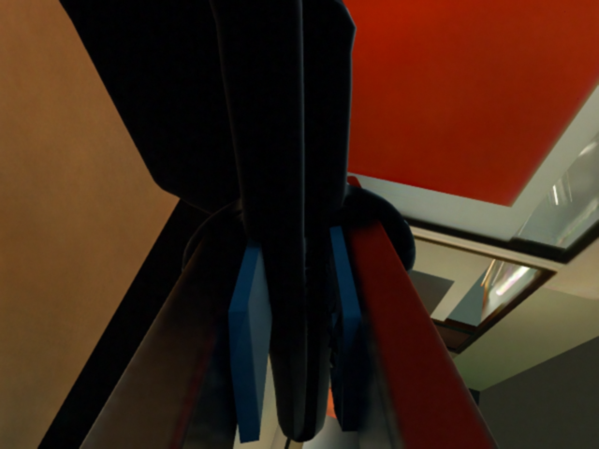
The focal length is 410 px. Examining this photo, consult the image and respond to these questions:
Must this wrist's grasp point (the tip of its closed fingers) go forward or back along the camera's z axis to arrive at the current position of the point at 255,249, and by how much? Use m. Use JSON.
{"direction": "back", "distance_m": 0.038}

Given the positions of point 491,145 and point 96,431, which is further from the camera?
point 491,145

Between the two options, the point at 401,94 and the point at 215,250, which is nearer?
the point at 215,250

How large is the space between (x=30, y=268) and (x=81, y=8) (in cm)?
20.8

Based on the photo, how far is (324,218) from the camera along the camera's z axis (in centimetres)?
6.5

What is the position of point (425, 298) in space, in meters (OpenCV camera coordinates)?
(0.301, 0.178, 0.973)

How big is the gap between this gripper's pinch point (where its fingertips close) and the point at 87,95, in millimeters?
249

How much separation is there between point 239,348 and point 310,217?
26mm

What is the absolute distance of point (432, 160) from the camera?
56.4cm

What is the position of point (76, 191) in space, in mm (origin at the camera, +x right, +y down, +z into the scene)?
(-160, -24, 292)

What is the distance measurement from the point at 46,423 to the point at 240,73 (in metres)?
0.382

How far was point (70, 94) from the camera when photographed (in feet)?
0.873

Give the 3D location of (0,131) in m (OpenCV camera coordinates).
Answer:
(-0.166, -0.052, 0.227)

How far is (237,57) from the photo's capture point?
1.63 inches

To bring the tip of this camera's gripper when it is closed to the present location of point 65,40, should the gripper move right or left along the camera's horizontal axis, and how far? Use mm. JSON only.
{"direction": "left", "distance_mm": 144}

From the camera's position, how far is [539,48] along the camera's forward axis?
39.2 centimetres

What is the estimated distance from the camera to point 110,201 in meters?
0.331

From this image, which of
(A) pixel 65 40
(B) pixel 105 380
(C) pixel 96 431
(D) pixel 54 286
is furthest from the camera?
(B) pixel 105 380

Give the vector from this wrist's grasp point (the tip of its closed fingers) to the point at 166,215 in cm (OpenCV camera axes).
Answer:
(-13.7, -0.7, 32.2)

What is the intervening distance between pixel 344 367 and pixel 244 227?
28mm

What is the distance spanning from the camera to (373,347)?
0.040 m

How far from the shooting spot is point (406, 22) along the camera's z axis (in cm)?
41.3

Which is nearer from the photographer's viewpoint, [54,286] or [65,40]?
[65,40]

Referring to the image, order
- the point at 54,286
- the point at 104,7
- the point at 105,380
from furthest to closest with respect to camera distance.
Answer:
the point at 105,380 → the point at 54,286 → the point at 104,7

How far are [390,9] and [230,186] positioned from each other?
1.115 feet

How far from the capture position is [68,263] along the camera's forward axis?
0.993 feet

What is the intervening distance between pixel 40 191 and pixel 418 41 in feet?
1.229
